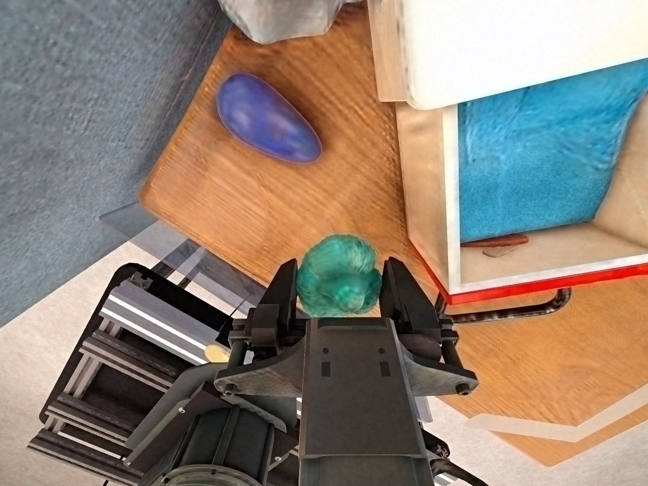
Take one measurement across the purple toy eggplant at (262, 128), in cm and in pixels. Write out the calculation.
Real size: about 3.8 cm
Endpoints: (249, 145), (287, 100)
Size in pixels = sqrt((287 - 249)^2 + (145 - 100)^2) = 59 px
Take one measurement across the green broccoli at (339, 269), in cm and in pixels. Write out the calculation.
Real size: about 4.8 cm
Endpoints: (339, 234), (339, 316)
Size in pixels = 316 - 234 = 82 px
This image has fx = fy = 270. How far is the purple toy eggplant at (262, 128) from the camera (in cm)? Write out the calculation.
Distance from the camera = focal length * real size / size in pixels = 270 * 3.8 / 59 = 17.4 cm
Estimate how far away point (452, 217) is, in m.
0.139
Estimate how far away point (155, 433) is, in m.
0.322
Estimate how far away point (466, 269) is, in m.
0.167
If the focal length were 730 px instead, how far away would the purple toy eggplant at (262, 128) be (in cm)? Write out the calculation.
Distance from the camera = focal length * real size / size in pixels = 730 * 3.8 / 59 = 47.0 cm
